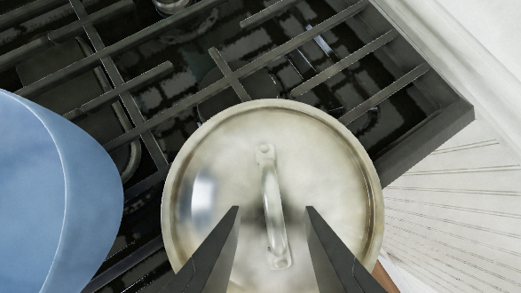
<question>Would you say the stove grate at (451, 103) is less than 100 mm from the gripper's fingertips?
[A] No
[B] Yes</question>
<answer>A</answer>
<question>Distance from the end of the fingers to the spot at pixel (139, 267), please.
[A] 182 mm
[B] 93 mm</question>
<answer>A</answer>
<question>sideways + vertical offset from gripper axis to the spot at pixel (215, 222)
[A] 48 mm right and 39 mm down
[B] 48 mm right and 39 mm up
[C] 48 mm left and 39 mm up
[D] 48 mm left and 39 mm down</question>
<answer>D</answer>
